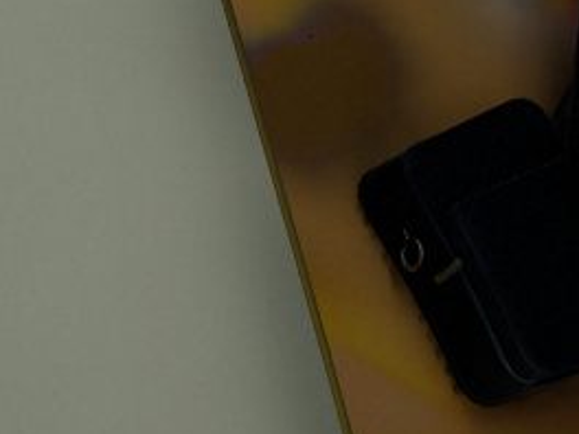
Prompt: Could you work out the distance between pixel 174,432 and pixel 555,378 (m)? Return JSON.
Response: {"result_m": 0.26}

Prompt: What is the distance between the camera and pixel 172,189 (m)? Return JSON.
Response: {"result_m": 3.84}

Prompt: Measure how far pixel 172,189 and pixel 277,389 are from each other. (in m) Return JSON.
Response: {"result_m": 0.13}

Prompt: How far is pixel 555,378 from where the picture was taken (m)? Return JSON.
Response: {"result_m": 3.91}

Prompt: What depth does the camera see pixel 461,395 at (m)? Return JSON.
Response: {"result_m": 3.92}

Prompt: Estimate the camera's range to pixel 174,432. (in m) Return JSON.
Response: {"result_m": 3.78}

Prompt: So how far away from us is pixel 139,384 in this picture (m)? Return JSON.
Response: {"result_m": 3.78}

